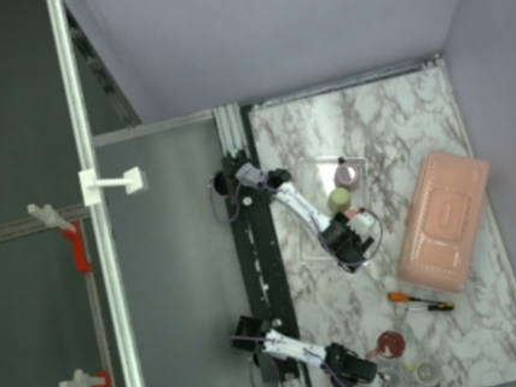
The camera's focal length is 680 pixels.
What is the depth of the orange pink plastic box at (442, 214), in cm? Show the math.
Real size ~ 43.0 cm
Edges: (427, 288), (455, 154)
Size in the image = sqrt((455 - 427)**2 + (288 - 154)**2) = 137 px
Distance from the camera = focal length * real size / size in the image = 680 * 43.0 / 137 = 213.4 cm
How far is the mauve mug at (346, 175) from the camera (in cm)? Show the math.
Real size ~ 8.6 cm
Edges: (334, 172), (359, 179)
Size in the image = sqrt((359 - 334)**2 + (179 - 172)**2) = 26 px
Distance from the camera = focal length * real size / size in the image = 680 * 8.6 / 26 = 224.9 cm
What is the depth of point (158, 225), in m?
2.390
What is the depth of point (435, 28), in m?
2.307
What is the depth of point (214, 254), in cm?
235.0
